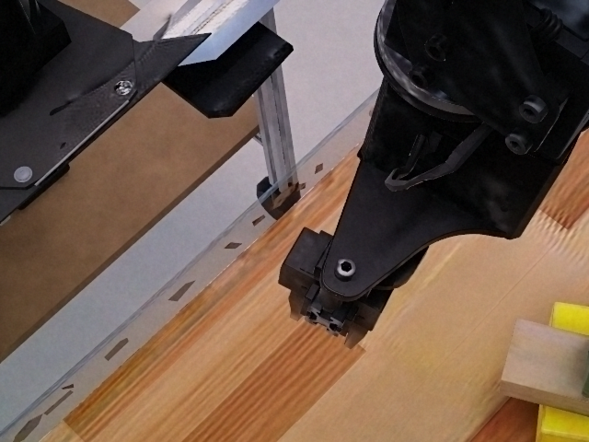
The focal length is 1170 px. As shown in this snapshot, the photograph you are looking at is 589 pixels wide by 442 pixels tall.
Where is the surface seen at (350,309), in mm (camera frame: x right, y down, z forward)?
(14, 23, 302)

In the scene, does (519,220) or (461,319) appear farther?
(461,319)

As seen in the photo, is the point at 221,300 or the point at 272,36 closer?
the point at 221,300

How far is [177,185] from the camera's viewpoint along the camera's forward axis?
1006mm

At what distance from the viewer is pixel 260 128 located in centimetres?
102.7

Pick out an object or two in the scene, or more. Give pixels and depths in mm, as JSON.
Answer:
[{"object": "plain wooden plank", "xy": [547, 369], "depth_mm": 466}]

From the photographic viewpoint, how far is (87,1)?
111.4cm

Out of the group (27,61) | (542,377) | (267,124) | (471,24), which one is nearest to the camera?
(471,24)

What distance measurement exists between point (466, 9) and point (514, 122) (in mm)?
28

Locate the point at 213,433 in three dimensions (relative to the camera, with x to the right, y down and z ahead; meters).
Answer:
(-0.035, 0.093, 0.510)

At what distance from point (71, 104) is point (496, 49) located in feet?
1.252

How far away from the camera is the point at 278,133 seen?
1.020 metres

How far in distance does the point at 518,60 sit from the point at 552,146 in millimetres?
31

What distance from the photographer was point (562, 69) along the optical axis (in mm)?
230

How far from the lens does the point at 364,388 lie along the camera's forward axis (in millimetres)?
515

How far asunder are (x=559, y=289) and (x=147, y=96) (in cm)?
59.9

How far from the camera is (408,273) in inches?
11.71

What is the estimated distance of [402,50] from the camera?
258 mm
